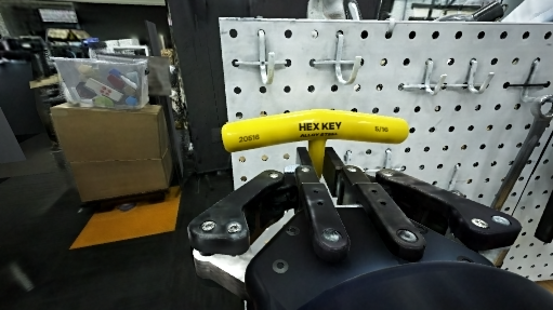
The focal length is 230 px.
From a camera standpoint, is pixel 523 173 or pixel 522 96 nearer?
pixel 522 96

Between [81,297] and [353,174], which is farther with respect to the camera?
[81,297]

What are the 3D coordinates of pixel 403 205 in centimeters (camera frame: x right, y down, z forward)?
(7.0, 2.8, 12.6)

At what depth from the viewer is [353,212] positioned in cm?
9.9

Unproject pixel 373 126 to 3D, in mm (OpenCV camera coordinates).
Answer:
(66, -19, 153)

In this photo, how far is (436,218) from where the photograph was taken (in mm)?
116

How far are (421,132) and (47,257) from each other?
201.9cm

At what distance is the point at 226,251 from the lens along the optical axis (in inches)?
3.23

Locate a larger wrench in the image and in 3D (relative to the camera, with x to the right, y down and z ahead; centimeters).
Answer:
(529,145), at (28.8, -1.1, 25.8)

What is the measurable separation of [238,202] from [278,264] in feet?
0.11

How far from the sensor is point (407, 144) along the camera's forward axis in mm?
277

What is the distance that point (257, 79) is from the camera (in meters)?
0.23

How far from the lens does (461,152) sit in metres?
0.29

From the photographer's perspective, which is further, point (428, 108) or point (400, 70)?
point (428, 108)

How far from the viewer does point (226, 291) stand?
1.18 m

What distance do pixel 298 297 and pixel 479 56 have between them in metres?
0.31

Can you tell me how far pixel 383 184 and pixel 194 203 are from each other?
193.0 centimetres

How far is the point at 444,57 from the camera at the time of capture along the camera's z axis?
240 millimetres
